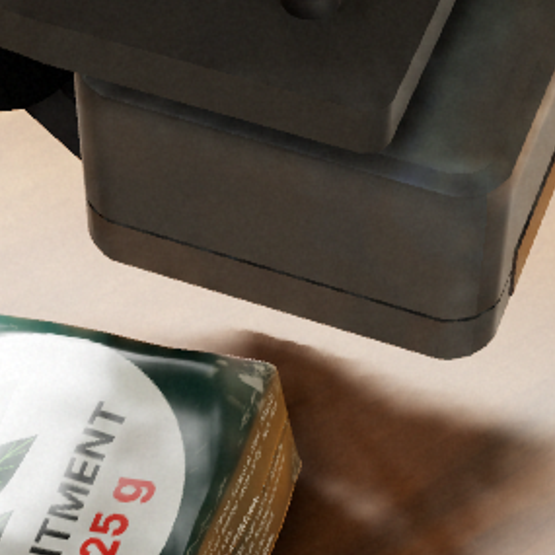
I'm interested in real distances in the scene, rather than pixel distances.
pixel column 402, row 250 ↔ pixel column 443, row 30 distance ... 0.8 in
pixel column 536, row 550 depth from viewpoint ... 12.0 in
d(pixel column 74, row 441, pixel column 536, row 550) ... 2.5 in
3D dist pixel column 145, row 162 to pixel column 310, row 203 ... 0.6 in
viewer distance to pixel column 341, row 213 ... 7.7 in
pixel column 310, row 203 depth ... 7.7 in
